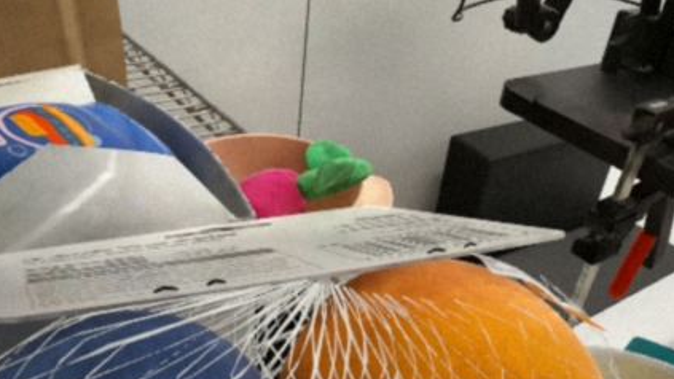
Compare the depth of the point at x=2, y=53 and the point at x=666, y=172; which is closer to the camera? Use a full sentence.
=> Out of the point at x=2, y=53 and the point at x=666, y=172, closest to the camera is the point at x=2, y=53.
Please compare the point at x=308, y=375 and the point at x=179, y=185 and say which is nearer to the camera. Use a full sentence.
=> Of the point at x=308, y=375 and the point at x=179, y=185, the camera is closer to the point at x=308, y=375.
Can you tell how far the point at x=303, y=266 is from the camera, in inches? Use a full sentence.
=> In camera coordinates, the point at x=303, y=266 has a depth of 4.2 inches.
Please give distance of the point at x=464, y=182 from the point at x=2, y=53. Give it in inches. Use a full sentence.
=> From the point at x=464, y=182 to the point at x=2, y=53 it is 50.5 inches.
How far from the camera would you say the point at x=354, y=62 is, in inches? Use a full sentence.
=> The range from the camera to the point at x=354, y=62 is 51.2 inches.
